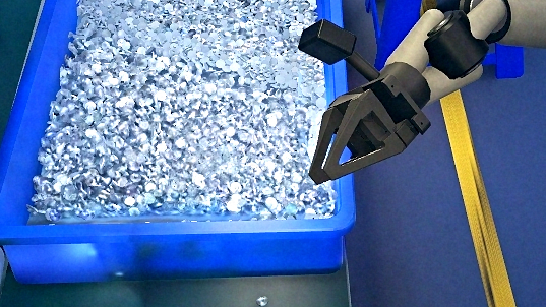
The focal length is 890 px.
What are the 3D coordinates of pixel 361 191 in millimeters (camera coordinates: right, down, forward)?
(211, 91, 2112)

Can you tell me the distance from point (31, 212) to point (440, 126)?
1378mm

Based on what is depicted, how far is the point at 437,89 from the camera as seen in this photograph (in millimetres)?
883

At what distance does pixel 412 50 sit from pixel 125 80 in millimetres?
502

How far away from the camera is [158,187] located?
109.4 cm

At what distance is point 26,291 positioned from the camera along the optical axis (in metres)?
1.038

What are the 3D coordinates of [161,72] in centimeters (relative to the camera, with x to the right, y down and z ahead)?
(-16.0, -11.6, 126.8)

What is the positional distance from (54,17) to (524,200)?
4.103ft

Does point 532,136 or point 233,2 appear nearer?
point 233,2

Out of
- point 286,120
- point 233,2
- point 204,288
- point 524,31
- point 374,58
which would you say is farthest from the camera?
point 374,58

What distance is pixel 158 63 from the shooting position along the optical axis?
128.7cm

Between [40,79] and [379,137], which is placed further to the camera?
[40,79]

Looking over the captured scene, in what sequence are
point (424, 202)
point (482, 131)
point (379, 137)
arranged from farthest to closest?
point (482, 131)
point (424, 202)
point (379, 137)

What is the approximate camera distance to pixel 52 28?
4.043 feet

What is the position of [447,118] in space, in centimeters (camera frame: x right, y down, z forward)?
(45.0, -9.0, 226.8)

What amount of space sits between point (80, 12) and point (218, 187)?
46.2cm

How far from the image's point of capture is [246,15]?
52.98 inches

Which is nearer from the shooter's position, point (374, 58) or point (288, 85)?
point (288, 85)

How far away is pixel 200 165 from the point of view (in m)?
1.112

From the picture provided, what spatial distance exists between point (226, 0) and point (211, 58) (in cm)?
13.8

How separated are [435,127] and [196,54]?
1.098m

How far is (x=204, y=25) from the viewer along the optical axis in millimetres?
1341

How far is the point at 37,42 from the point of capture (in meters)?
1.192
